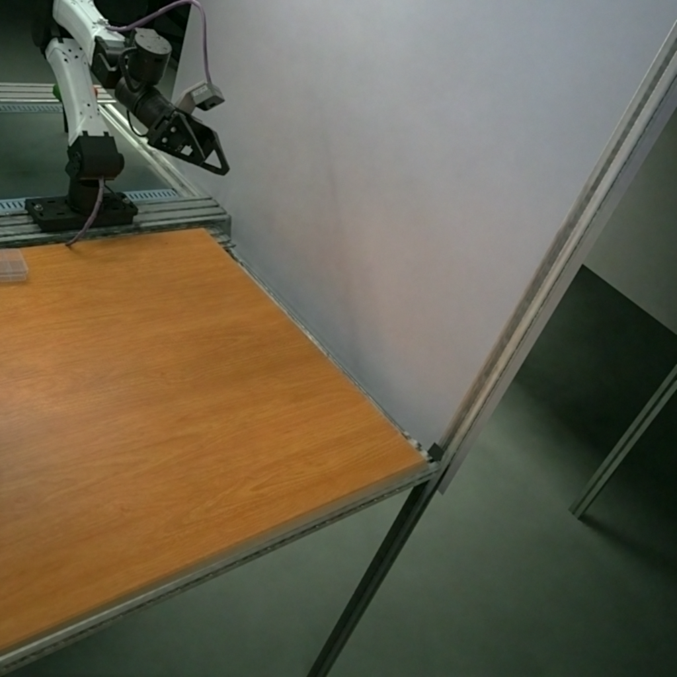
**Find the depth of pixel (x=76, y=129). Tell me briefly.**
It's 4.6 ft away.

**Find the depth of pixel (x=453, y=168). Tell me briefly.**
It's 4.1 ft away.

**Find the depth of pixel (x=229, y=179). Tell me briefly.**
It's 5.6 ft away.

**Find the depth of pixel (x=410, y=565). Tell me briefly.**
It's 7.0 ft away.

